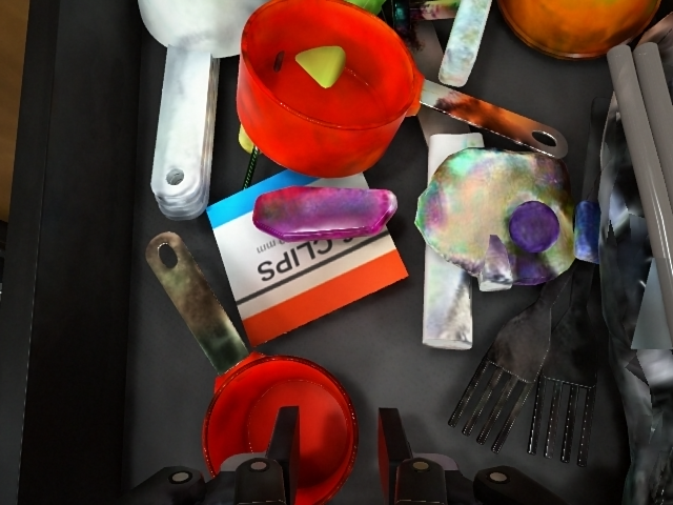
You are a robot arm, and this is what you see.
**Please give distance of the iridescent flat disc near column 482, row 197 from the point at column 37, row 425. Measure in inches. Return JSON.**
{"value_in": 7.2}

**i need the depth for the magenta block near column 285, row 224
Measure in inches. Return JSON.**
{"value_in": 9.6}

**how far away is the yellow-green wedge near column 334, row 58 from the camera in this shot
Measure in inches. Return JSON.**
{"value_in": 11.0}

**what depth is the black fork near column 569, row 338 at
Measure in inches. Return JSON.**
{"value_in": 9.8}

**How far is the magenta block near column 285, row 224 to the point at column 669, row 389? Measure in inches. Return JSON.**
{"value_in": 5.9}

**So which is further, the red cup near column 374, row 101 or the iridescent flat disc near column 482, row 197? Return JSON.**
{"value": "red cup"}

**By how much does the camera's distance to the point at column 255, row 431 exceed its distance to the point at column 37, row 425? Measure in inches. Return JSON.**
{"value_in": 1.8}

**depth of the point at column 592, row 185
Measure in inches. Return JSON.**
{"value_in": 10.2}

